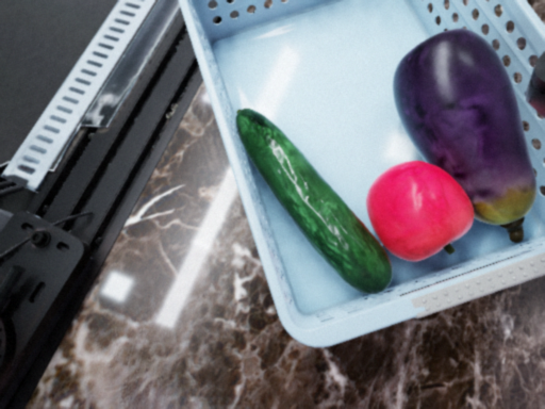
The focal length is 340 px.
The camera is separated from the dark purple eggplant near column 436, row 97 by 221 mm.
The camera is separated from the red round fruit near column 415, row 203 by 202 mm.
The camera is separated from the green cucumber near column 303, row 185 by 239 mm.
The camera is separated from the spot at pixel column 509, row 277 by 167 mm.
